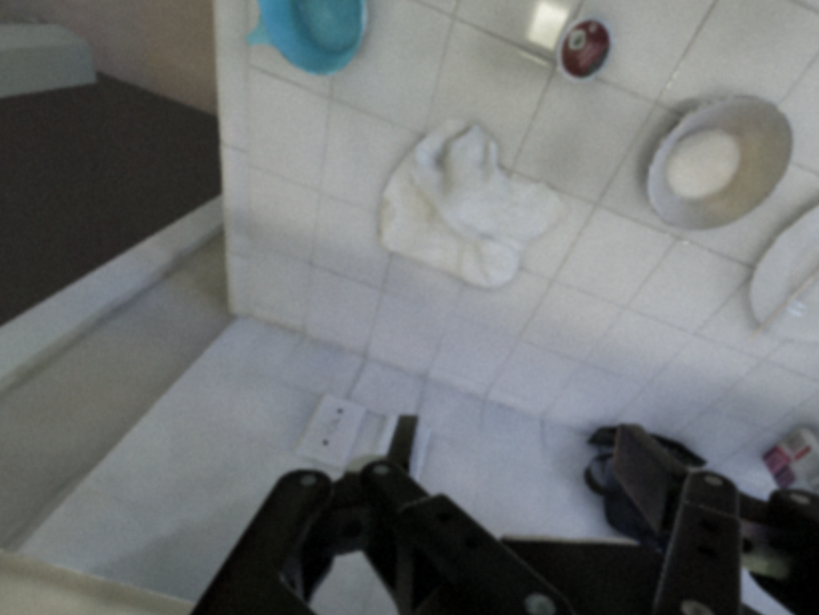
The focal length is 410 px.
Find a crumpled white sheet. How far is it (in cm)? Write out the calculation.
Position in the image: (460, 218)
Edges: (401, 163), (519, 260)
Apparent span = √((519 - 401)² + (260 - 163)²) = 153 px
Actual span ≈ 19.2 cm
Depth = focal length × actual span / apparent span = 410 × 19.2 / 153 = 51.5 cm
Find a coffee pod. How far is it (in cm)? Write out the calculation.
Position in the image: (594, 44)
Edges: (565, 28), (605, 67)
Apparent span = √((605 - 565)² + (67 - 28)²) = 56 px
Actual span ≈ 4.9 cm
Depth = focal length × actual span / apparent span = 410 × 4.9 / 56 = 35.9 cm
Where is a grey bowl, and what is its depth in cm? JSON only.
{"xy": [748, 116], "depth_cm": 40.0}
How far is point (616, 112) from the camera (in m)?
0.437
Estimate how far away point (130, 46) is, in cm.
129.3
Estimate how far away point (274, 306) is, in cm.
67.5
